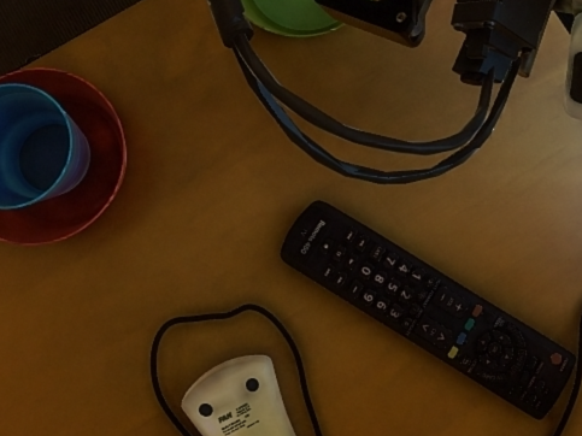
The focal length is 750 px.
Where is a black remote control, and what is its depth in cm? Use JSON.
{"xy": [401, 286], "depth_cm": 52.2}
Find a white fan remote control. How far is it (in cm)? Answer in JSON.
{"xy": [245, 396], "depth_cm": 49.1}
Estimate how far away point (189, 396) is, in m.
0.488
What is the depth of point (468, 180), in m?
0.556
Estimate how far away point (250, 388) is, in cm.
49.0
